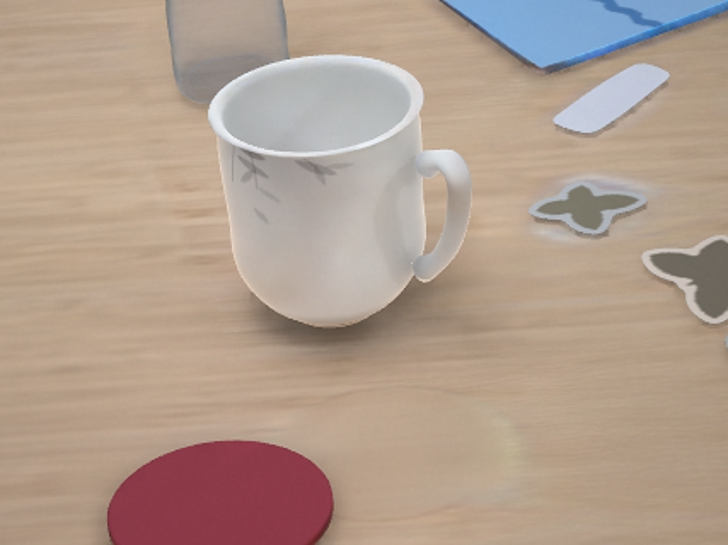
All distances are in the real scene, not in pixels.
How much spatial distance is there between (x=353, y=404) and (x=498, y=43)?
1.078ft

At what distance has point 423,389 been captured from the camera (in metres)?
1.30

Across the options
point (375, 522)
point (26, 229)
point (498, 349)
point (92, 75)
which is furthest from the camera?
point (92, 75)

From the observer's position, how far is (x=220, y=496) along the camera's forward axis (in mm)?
1240

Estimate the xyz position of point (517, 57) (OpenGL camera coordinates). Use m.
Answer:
(0.079, 0.111, -1.551)

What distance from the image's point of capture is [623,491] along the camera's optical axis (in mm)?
1231

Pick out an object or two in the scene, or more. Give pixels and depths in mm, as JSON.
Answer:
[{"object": "grey green sticker", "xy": [577, 205], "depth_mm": 1421}, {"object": "white mug", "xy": [321, 200], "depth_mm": 1289}, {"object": "white sticker", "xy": [611, 94], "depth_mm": 1509}, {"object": "dark grey sticker", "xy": [716, 275], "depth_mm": 1359}]

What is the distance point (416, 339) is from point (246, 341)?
0.08m

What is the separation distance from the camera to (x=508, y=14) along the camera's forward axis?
1.59 metres

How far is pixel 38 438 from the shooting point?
1295 millimetres

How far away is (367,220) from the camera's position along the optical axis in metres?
1.30

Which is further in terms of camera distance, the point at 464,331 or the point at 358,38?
the point at 358,38

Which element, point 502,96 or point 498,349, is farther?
point 502,96

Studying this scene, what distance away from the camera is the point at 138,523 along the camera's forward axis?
122.9cm

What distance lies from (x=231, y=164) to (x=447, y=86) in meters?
0.26

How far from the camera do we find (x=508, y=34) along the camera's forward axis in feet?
5.14

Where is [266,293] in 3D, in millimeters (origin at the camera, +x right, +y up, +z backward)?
(-43, -9, -1328)

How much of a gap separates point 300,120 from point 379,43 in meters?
0.23
